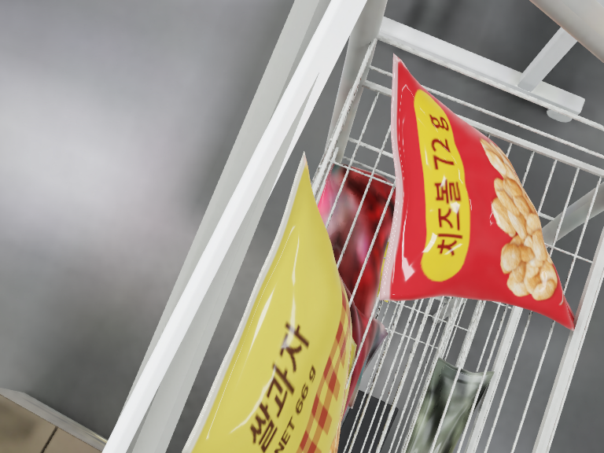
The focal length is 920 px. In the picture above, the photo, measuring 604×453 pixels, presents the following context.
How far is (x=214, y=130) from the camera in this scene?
1.75 metres

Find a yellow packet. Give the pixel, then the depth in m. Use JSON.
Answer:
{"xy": [277, 337], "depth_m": 0.584}

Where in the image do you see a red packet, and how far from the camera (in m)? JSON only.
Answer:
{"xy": [472, 200], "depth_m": 0.668}

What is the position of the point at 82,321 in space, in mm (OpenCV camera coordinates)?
(-395, 170, 1654)

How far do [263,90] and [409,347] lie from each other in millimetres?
1366

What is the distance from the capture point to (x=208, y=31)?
5.891 ft

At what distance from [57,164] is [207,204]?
0.29 metres

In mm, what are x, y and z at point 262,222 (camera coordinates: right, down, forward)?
(-74, -8, 1718)

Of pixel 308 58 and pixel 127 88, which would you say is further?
pixel 127 88

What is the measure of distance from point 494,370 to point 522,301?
0.33 m

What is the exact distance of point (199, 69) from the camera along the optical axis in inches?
69.95

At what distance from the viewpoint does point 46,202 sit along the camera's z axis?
1697mm

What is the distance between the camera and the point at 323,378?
622 millimetres

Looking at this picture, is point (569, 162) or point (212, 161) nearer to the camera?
point (569, 162)

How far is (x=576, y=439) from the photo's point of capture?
1.67 metres

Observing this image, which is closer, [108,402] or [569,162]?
[569,162]

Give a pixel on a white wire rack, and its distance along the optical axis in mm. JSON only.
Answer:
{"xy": [176, 340], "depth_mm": 321}

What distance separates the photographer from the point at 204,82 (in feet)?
5.81

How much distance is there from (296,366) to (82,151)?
1.23 metres

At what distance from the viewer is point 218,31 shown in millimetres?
1797
